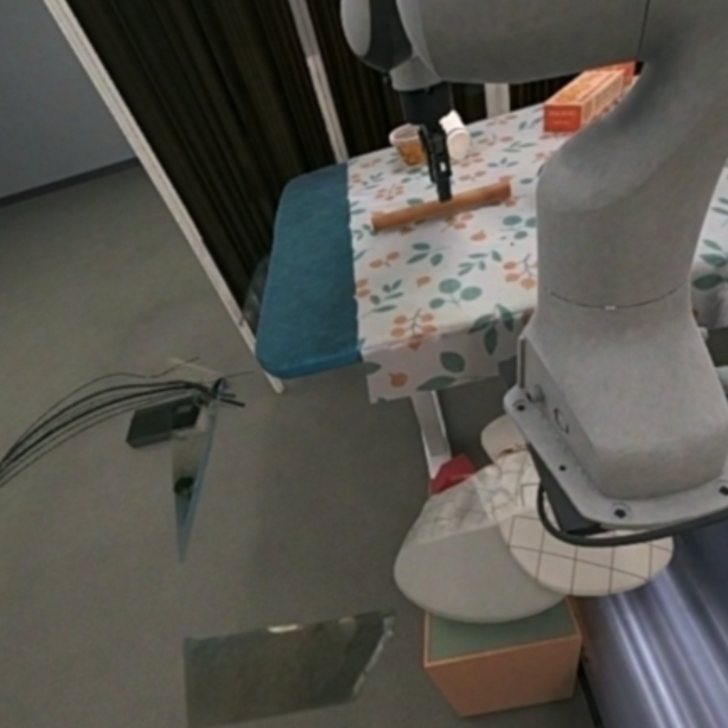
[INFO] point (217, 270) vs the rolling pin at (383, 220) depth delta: 61 cm
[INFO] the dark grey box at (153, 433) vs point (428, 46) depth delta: 143 cm
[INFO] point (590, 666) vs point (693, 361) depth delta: 33 cm
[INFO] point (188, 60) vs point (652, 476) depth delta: 85 cm
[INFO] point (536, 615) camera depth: 62 cm
